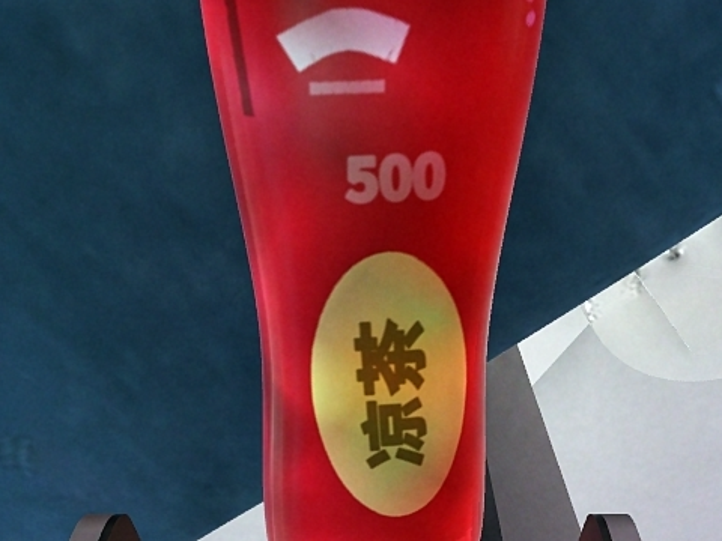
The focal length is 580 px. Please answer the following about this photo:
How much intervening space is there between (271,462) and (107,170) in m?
0.095

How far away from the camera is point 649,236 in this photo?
6.78 inches

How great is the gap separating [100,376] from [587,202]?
0.170m

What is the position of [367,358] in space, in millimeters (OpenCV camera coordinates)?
(2, 19, 126)

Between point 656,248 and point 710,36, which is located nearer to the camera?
point 710,36

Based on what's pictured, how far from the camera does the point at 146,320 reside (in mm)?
194

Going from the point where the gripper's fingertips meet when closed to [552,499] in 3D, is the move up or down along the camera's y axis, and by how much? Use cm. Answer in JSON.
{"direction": "down", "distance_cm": 11.0}

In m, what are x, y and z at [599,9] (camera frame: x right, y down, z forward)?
(0.061, -0.067, 0.145)

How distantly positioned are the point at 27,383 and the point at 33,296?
37 mm

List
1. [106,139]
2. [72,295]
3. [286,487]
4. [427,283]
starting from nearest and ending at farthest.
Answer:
[427,283], [286,487], [106,139], [72,295]

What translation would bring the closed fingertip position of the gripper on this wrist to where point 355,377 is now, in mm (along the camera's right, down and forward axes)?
(-1, -24, 11)

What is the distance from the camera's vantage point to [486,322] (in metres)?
0.131

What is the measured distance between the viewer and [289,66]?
9.6 cm

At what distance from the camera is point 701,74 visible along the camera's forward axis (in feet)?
0.494

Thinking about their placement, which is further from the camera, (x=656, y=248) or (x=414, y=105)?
(x=656, y=248)

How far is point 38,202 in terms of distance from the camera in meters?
0.177

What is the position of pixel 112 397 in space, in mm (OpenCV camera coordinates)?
(-87, 45, 209)

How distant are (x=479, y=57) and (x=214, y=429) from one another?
0.167 m

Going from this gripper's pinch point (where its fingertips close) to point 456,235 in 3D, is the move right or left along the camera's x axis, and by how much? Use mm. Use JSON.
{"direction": "right", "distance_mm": 18}

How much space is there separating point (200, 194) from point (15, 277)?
0.223 ft

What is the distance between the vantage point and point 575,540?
38.3 centimetres

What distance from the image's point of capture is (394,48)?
9.4 centimetres

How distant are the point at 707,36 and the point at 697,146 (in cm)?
2.9

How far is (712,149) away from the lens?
0.159 m

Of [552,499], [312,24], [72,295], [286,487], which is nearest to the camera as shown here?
[312,24]

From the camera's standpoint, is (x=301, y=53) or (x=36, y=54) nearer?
(x=301, y=53)

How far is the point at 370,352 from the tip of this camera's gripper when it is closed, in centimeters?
3.1
